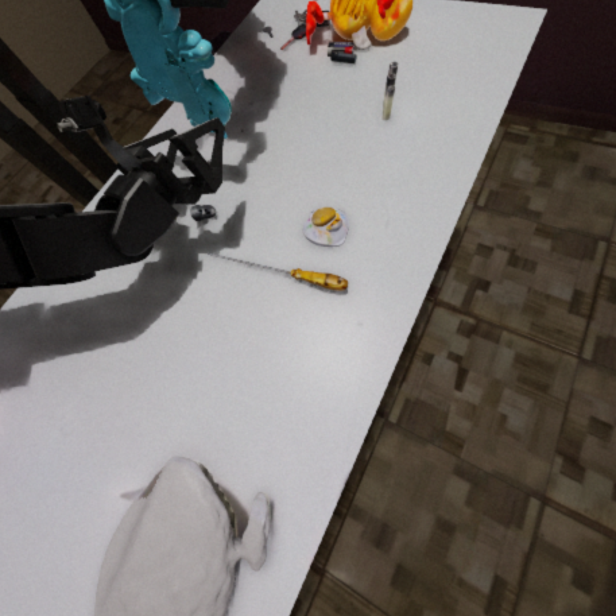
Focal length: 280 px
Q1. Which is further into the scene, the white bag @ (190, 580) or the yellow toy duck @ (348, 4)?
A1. yellow toy duck

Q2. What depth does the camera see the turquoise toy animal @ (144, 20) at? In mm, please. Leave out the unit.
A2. 303

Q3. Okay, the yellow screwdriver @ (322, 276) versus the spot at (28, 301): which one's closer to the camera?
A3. yellow screwdriver @ (322, 276)

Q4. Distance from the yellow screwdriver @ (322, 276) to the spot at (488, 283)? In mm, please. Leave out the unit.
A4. 1240

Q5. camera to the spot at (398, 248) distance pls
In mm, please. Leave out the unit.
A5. 409

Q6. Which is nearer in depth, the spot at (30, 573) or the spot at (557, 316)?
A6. spot at (30, 573)

